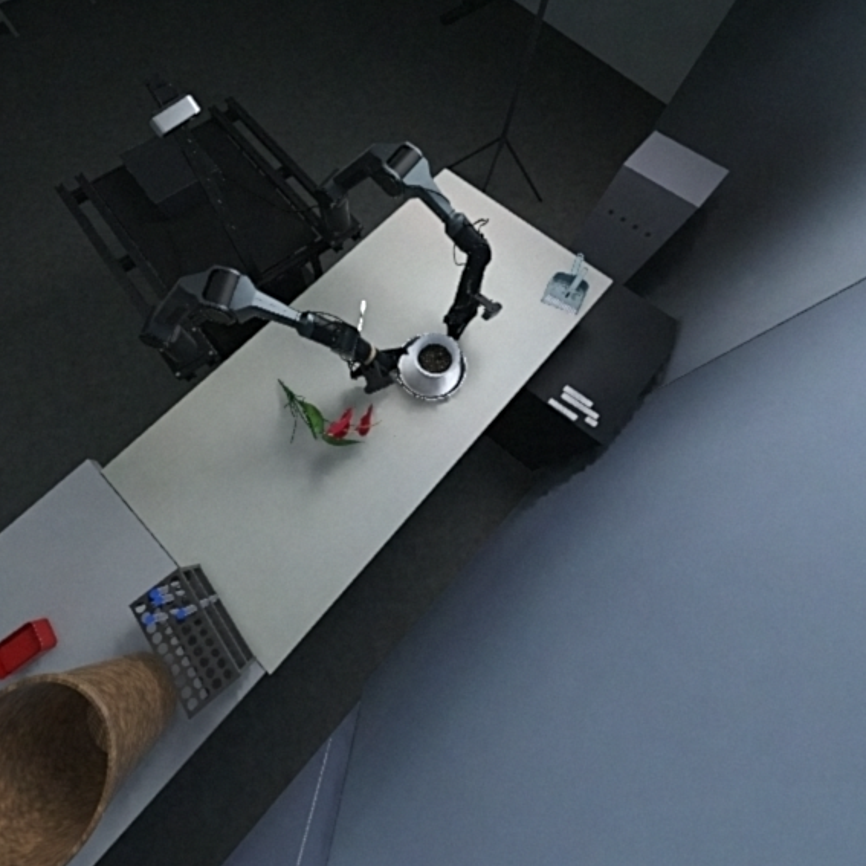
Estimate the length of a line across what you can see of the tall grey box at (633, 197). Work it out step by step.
True span ≈ 27.1 cm
Edge pixels: (612, 180), (673, 231)
Apparent span = √((673 − 612)² + (231 − 180)²) = 80 px
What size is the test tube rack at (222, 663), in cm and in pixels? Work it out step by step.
True span ≈ 26.5 cm
Edge pixels: (158, 582), (223, 690)
Apparent span = √((223 − 158)² + (690 − 582)²) = 126 px
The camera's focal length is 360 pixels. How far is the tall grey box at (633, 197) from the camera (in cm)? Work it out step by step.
Distance from the camera = focal length × true span / apparent span = 360 × 27.1 / 80 = 122.0 cm
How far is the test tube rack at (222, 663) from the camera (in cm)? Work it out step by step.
Distance from the camera = focal length × true span / apparent span = 360 × 26.5 / 126 = 75.7 cm
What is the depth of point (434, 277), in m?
1.101
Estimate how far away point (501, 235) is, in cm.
114.3
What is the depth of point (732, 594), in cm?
39.9
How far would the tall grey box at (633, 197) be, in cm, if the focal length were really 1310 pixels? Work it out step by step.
Distance from the camera = focal length × true span / apparent span = 1310 × 27.1 / 80 = 443.8 cm
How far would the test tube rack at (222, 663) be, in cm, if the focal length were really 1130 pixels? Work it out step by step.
Distance from the camera = focal length × true span / apparent span = 1130 × 26.5 / 126 = 237.7 cm
